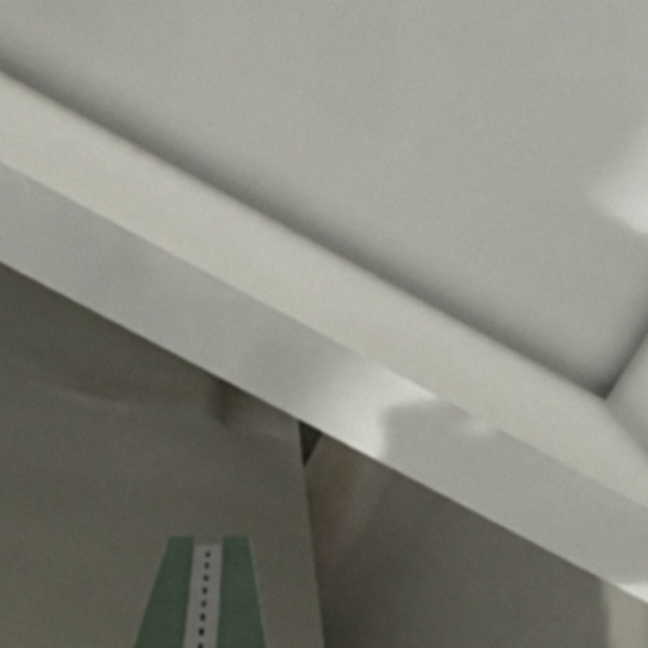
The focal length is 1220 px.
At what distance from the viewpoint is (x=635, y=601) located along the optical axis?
0.420m

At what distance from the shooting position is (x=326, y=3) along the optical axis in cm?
29.8

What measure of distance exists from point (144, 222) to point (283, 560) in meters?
0.361

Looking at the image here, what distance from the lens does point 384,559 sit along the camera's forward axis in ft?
2.265

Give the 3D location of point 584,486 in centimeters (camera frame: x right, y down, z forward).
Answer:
(4.8, 3.0, 23.1)

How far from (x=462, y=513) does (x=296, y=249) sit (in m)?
0.347

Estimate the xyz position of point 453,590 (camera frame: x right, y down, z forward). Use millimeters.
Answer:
(59, 122, 575)

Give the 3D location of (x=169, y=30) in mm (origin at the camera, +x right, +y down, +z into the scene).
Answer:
(-38, -73, 297)

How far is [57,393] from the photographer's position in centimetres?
59.7

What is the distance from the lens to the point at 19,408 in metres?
0.557

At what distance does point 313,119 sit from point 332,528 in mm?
552

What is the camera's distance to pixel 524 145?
0.310m

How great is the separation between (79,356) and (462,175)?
39.3 centimetres

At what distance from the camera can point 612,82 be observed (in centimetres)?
30.7

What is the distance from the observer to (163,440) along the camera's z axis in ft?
2.026

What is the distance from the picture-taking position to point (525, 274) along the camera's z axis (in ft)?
1.046

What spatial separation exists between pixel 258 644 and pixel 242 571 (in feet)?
0.074
